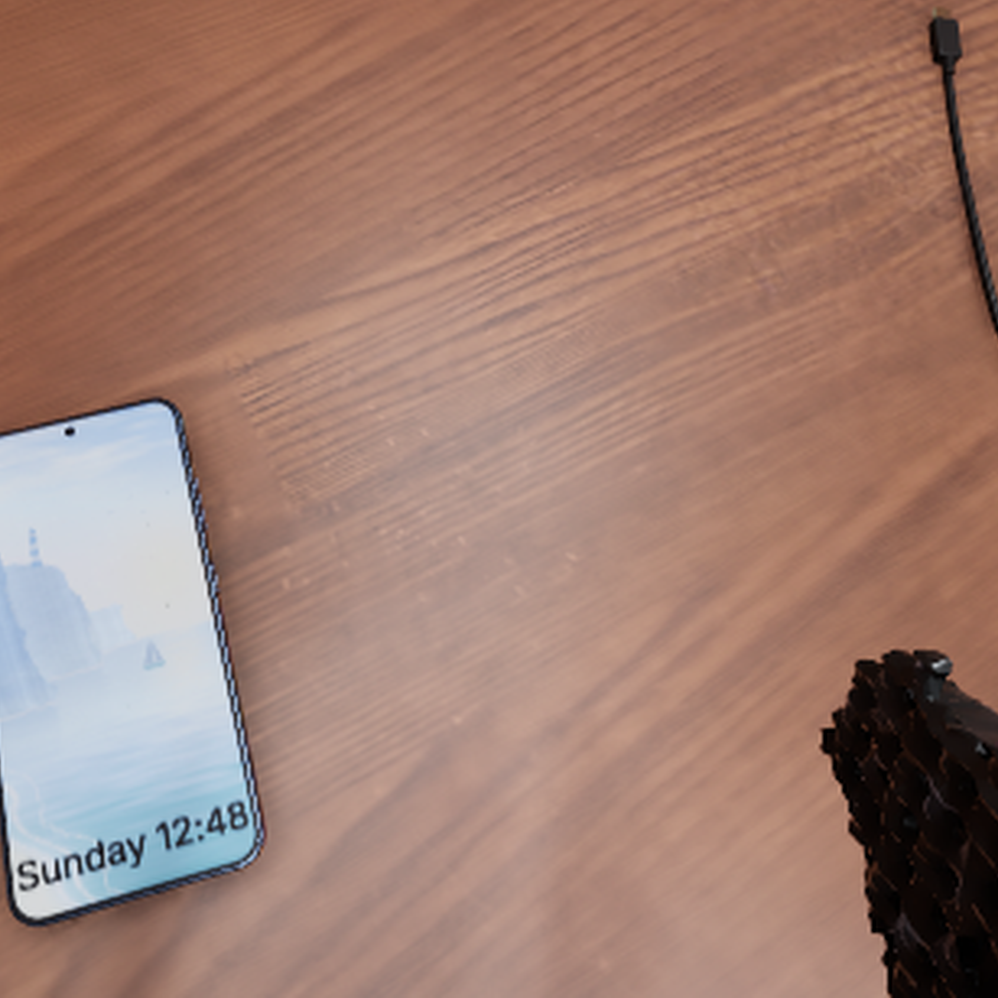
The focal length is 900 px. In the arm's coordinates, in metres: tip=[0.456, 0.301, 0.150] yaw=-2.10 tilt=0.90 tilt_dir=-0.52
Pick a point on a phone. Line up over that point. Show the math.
Phone: pixel (108, 625)
Spot straight below the gripper: (387, 765)
Offset right in the image ≈ -0.092 m
Offset up in the image ≈ 0.040 m
Image right, in the arm's axes = (cos(yaw), sin(yaw)) = (cos(-2.10), sin(-2.10)) = (-0.505, -0.863)
Image up, in the arm's axes = (-sin(yaw), cos(yaw)) = (0.863, -0.505)
Move = offset right × image right + offset up × image up = -0.092 × (-0.505, -0.863) + 0.040 × (0.863, -0.505) = (0.081, 0.059) m
Target = tip + move = (0.456, 0.301) + (0.081, 0.059) = (0.537, 0.360) m
Length of the move = √(0.081² + 0.059²) = 0.100 m
Already lined up (within 0.02 m)? 0.100 ≥ 0.02, so no
